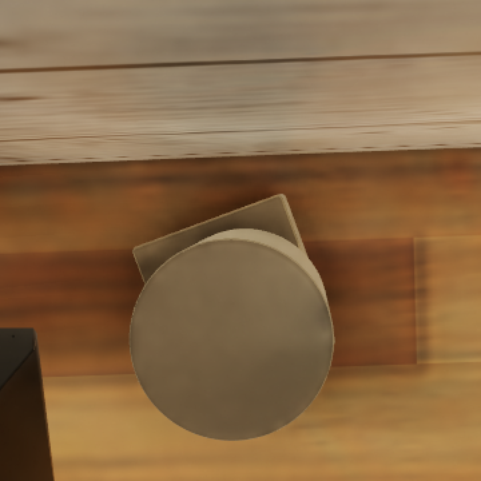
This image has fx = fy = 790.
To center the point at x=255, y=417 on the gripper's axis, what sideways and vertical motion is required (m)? left by 0.008 m, then down by 0.017 m
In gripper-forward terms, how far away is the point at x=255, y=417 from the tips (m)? 0.030 m
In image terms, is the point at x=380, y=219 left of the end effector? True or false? false
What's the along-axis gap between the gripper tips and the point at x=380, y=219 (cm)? 9.4 cm
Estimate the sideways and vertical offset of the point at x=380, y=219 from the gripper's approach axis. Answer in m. right by 0.015 m, then down by 0.010 m
